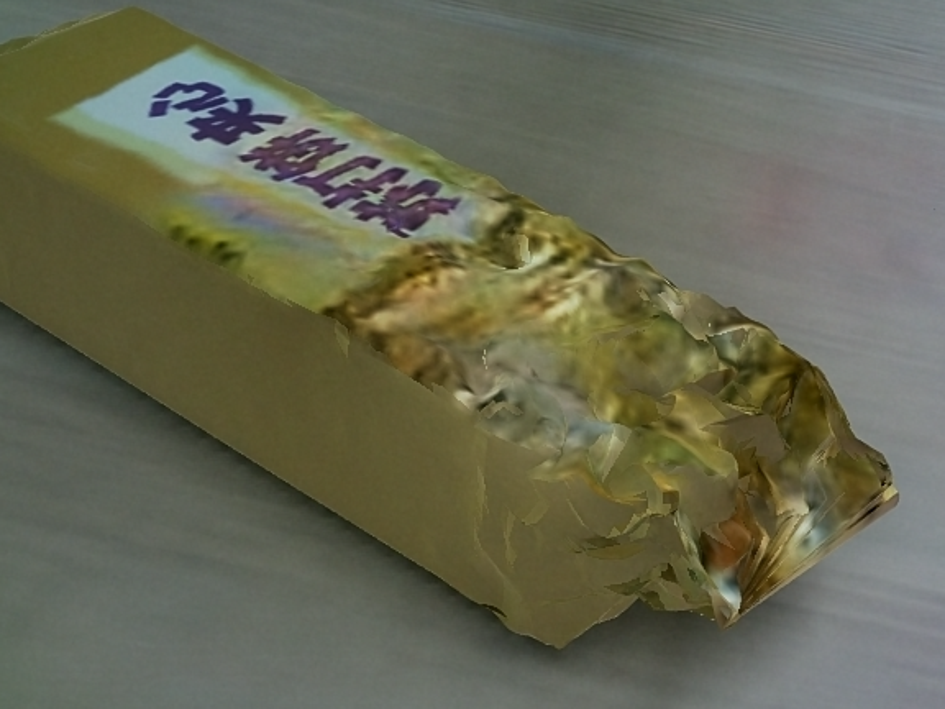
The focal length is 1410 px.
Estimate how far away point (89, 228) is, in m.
0.262
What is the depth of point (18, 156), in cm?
26.5
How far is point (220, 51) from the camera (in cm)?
30.2
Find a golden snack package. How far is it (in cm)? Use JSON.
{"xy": [409, 391], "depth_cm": 23.1}
